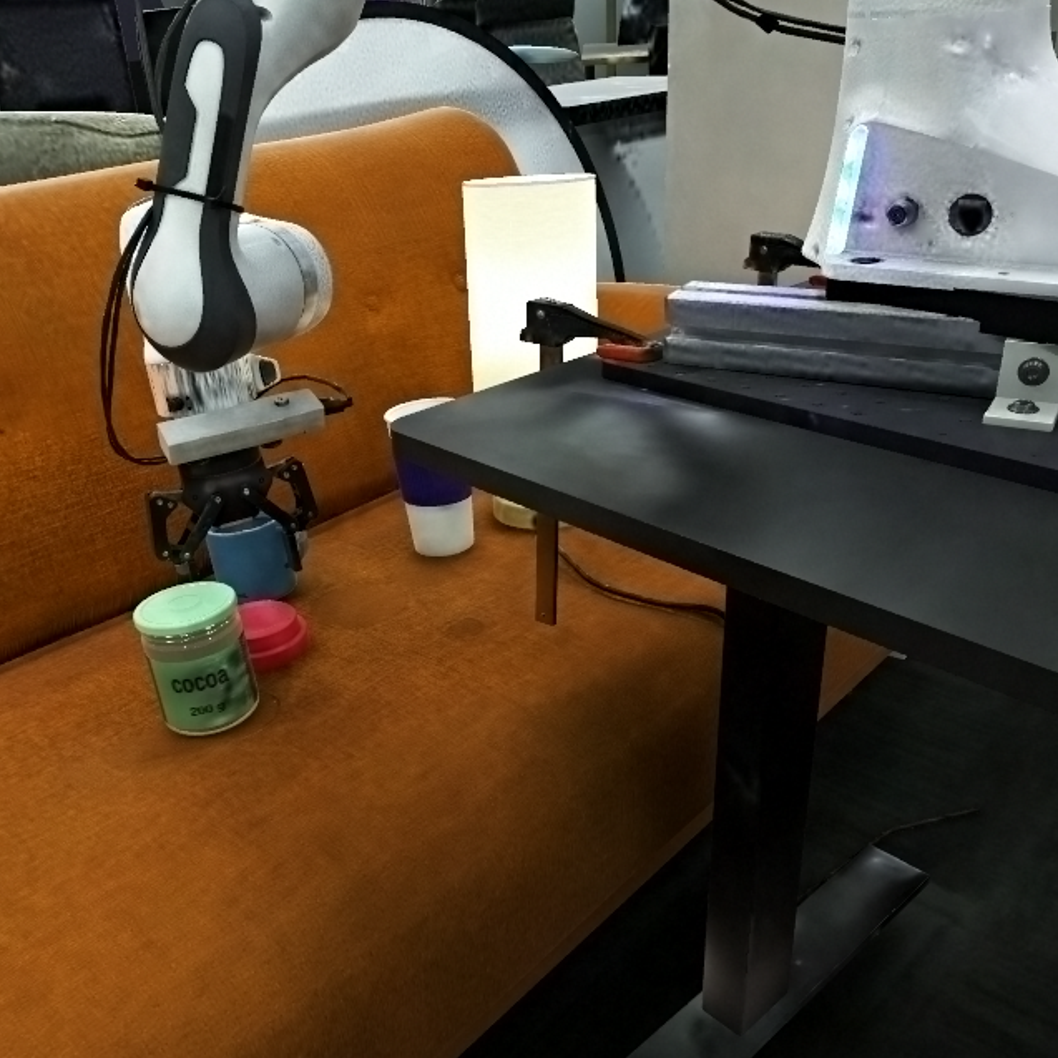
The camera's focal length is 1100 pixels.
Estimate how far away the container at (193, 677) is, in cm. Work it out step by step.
True size ≈ 8.3 cm
Edge pixels: (154, 688), (252, 663)
Size in the image = √((252 - 154)² + (688 - 663)²) = 101 px
Distance = focal length × true size / size in the image = 1100 × 8.3 / 101 = 90.4 cm
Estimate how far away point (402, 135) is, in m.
1.54
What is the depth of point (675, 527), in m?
0.54
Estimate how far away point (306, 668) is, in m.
1.02
